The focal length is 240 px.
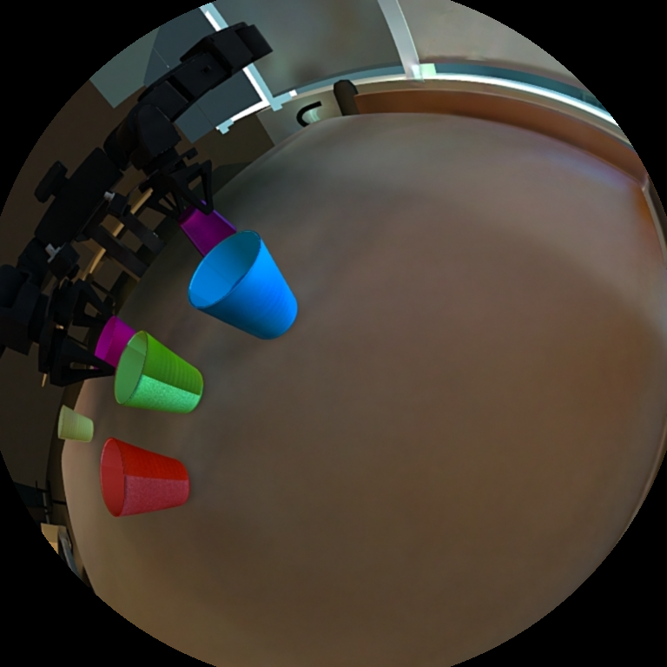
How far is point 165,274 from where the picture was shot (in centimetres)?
41.6

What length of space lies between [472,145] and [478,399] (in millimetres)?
397

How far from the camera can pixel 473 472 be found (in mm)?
122

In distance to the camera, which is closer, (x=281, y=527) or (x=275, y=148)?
(x=281, y=527)

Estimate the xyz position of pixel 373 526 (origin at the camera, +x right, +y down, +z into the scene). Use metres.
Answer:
(0.027, 0.132, 0.128)

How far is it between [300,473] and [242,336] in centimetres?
14.9

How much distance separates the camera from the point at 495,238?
188 millimetres

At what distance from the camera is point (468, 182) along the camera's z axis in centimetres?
23.2

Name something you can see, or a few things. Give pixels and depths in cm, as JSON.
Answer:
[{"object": "green plastic cup", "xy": [154, 365], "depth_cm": 16.8}, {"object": "cream plastic cup", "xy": [83, 429], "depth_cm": 28.8}, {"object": "red plastic cup", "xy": [164, 486], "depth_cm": 15.2}, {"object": "blue plastic cup", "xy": [241, 297], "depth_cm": 15.6}]

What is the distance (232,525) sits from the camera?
0.156 m

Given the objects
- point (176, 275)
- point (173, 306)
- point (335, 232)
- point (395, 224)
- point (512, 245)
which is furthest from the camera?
point (176, 275)

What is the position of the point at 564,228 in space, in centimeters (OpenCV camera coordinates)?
(25.0, -11.3, 16.0)

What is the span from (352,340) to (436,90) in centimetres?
60.6

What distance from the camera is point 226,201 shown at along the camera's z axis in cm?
45.8

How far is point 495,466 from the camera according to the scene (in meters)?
0.118

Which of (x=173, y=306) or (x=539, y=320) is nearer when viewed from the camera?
(x=539, y=320)

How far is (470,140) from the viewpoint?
10.91 inches

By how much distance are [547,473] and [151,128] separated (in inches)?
20.40
